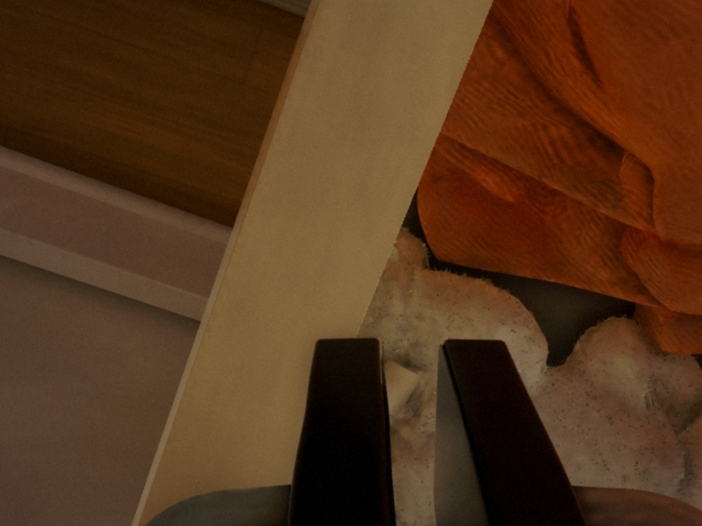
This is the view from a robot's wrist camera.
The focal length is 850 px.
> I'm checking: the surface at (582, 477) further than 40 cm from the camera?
no
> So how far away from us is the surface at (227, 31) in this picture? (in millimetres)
802 mm
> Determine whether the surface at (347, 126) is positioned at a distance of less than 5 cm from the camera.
no
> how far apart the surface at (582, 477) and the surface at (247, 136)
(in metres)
0.624 m
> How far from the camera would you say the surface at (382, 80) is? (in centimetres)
11.8 cm
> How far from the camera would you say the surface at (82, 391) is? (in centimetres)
55.3 cm
